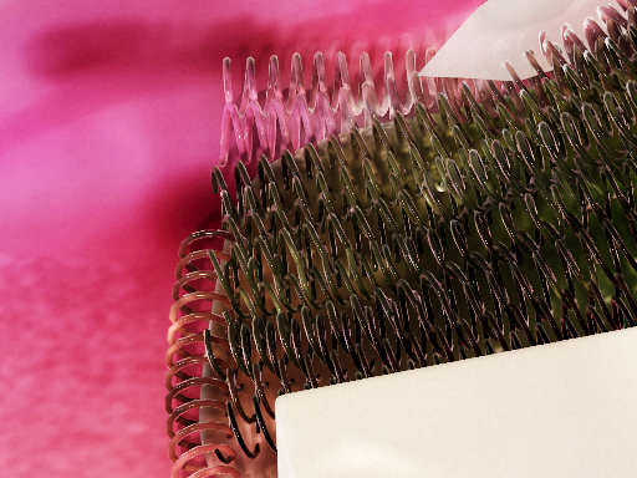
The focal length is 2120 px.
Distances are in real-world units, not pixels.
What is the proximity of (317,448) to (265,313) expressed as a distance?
8.2 centimetres

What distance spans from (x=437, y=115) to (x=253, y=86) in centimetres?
4.7

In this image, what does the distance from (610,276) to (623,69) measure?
2.51 inches

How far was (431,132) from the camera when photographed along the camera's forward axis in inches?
20.23

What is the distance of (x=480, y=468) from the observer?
1.366 ft

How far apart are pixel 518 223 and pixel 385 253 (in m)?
0.033

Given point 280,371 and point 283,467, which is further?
point 280,371

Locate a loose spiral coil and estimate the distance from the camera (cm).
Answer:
(268, 145), 53.1 cm

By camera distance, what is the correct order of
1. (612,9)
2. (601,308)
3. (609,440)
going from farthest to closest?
(612,9), (601,308), (609,440)

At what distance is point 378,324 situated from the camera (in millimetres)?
491

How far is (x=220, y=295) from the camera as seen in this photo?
0.500 m

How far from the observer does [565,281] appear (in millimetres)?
486

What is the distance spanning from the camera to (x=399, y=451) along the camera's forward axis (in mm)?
419

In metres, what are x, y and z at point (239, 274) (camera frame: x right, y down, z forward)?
(-0.019, 0.009, 0.515)

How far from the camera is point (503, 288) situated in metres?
0.489

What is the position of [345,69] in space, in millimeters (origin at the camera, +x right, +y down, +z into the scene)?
(7, -43, 537)

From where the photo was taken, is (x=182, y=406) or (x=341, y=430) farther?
(x=182, y=406)

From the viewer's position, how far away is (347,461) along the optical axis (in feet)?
1.370
